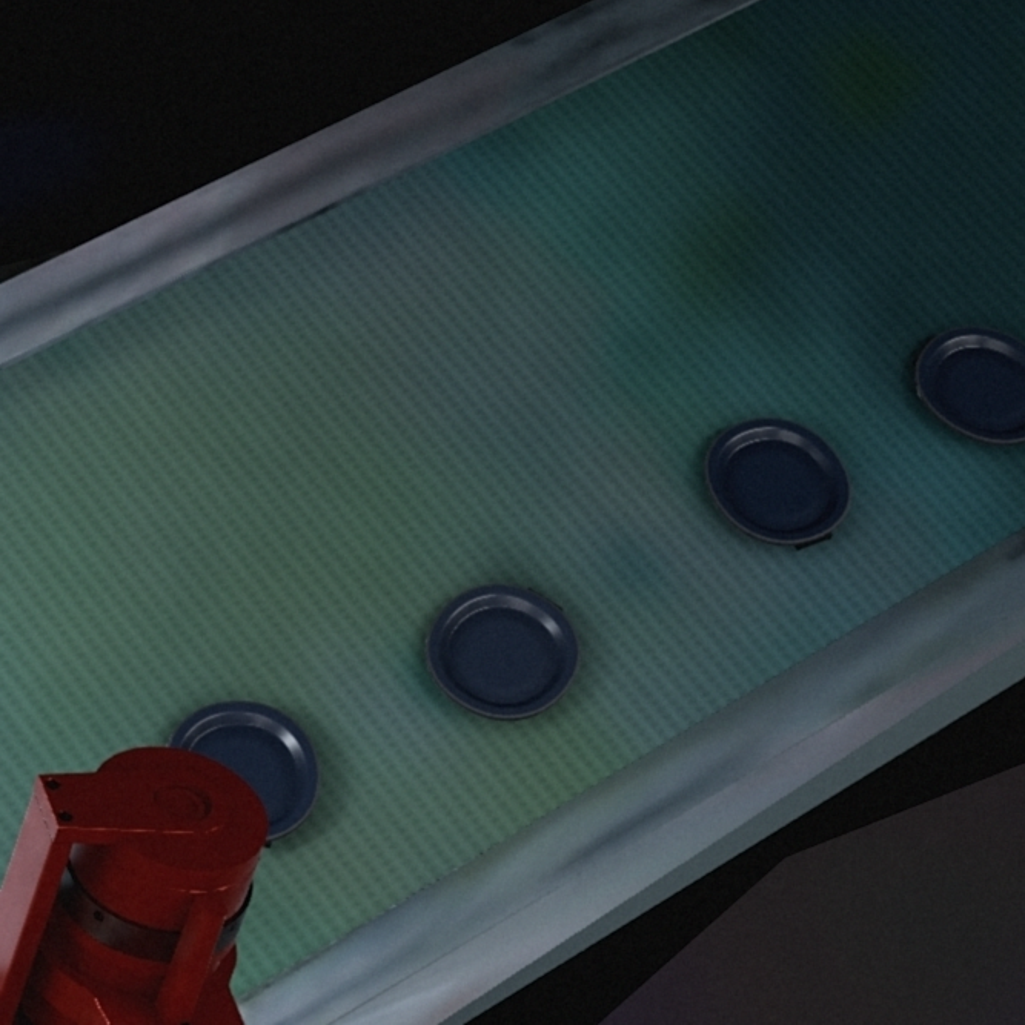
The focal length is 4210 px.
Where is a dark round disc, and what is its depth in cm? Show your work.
Position in the image: (746, 475)
Edges: (714, 439), (840, 523)
Size in pixels = √((840 - 714)² + (523 - 439)²) = 151 px
Real size ≈ 6.8 cm
Depth = focal length × real size / size in pixels = 4210 × 6.8 / 151 = 189.6 cm
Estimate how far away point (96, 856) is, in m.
1.41
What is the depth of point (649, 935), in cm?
305.5
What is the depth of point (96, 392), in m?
1.85
